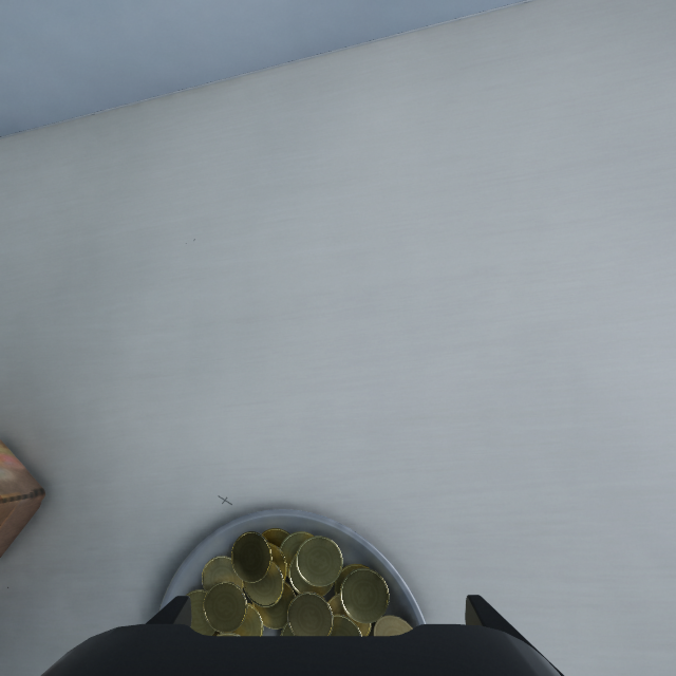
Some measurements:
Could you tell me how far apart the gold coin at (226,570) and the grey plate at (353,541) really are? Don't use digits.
one hundred one millimetres
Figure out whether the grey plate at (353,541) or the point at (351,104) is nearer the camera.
the grey plate at (353,541)
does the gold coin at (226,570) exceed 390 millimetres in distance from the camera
no
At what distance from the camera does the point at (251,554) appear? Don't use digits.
three hundred millimetres
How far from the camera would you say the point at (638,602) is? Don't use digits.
two hundred fifty-eight millimetres
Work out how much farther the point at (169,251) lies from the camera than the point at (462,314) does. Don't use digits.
sixty-two millimetres
